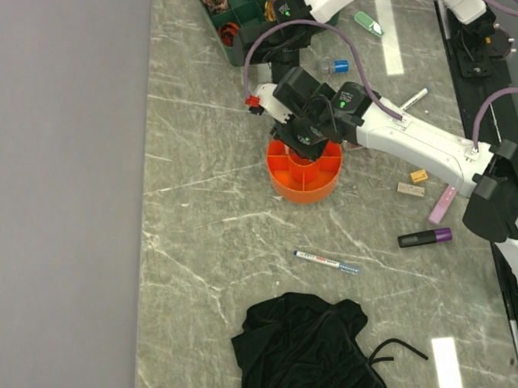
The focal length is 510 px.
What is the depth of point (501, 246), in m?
0.77
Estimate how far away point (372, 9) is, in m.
1.26
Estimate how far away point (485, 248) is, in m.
1.02
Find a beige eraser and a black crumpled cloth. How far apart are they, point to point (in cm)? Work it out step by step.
Beige eraser: pixel (412, 190), depth ≈ 106.1 cm
Black crumpled cloth: pixel (283, 351), depth ≈ 92.1 cm
Offset in the image plane ≈ 38.7 cm
Depth offset = 106.1 - 92.1 = 14.0 cm
Total distance = √(offset in the image plane² + depth offset²) = √(38.7² + 14.0²) = 41.2 cm
